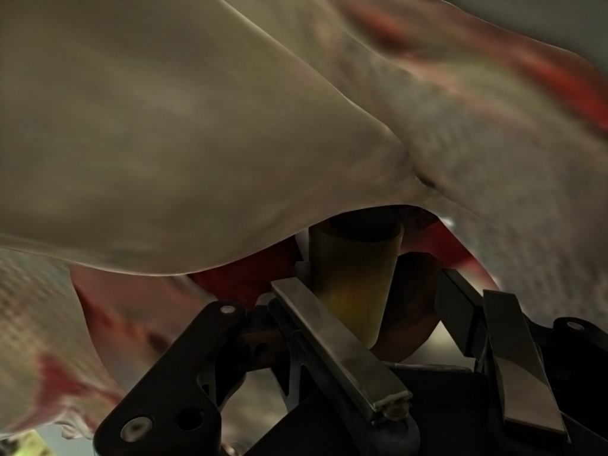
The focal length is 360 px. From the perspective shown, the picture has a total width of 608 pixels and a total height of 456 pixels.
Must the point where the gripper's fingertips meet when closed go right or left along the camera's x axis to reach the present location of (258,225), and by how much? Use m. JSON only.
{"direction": "left", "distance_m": 0.041}

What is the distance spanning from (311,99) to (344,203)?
35mm

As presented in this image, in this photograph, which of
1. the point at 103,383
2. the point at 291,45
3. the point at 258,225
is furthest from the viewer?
the point at 103,383

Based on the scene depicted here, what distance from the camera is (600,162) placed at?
0.350 ft

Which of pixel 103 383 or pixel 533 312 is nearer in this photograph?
pixel 533 312

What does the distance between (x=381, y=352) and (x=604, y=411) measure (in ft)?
0.354

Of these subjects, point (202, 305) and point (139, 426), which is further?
point (202, 305)

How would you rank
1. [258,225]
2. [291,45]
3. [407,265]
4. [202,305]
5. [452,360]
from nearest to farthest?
1. [258,225]
2. [291,45]
3. [407,265]
4. [452,360]
5. [202,305]

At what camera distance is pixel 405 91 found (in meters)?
0.117

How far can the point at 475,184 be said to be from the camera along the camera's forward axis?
119mm

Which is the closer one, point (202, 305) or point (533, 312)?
point (533, 312)

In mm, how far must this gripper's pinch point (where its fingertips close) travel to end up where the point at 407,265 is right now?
22

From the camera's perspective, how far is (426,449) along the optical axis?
71 millimetres

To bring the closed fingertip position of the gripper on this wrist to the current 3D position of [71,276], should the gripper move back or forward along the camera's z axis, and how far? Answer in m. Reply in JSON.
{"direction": "forward", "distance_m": 0.103}

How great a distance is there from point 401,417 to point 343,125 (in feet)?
0.177

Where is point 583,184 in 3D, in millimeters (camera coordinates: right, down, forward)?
(84, -13, 107)

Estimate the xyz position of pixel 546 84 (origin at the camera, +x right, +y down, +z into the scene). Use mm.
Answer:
(81, -48, 119)

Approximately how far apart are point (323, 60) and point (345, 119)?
0.059 metres

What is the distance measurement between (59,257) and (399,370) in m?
0.080

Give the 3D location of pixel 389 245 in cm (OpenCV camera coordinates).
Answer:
(3.6, 0.7, 14.8)

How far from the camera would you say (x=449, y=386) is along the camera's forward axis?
0.087 meters

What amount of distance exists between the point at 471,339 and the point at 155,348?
0.241 m

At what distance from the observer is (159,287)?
0.250 m

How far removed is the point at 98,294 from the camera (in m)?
0.272

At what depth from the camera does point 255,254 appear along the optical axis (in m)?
0.145

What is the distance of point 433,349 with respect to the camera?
0.209 metres

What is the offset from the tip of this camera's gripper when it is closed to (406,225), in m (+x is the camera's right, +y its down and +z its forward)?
(0.016, -0.026, -0.001)
